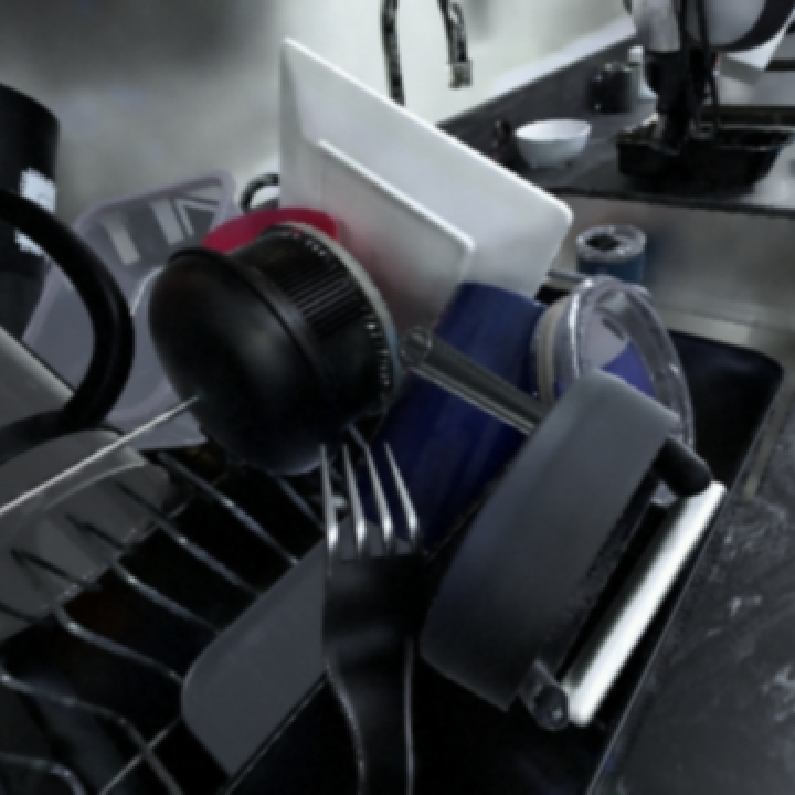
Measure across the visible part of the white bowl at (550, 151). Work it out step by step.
Actual size ≈ 10.4 cm
Opposite edges: (517, 144), (584, 144)
Size in pixels = 584 − 517 = 67 px
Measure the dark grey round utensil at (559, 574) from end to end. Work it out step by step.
Actual size ≈ 7.3 cm
Opposite edges: (485, 697), (662, 405)
Size in pixels = √((662 − 485)² + (697 − 405)²) = 341 px
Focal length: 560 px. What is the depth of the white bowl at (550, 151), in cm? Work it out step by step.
Depth = focal length × actual size / size in pixels = 560 × 10.4 / 67 = 86.9 cm
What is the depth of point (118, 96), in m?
0.472
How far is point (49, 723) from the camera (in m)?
0.248
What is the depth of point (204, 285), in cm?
19.2
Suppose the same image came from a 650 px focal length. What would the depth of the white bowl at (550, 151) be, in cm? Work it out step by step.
Depth = focal length × actual size / size in pixels = 650 × 10.4 / 67 = 100.9 cm
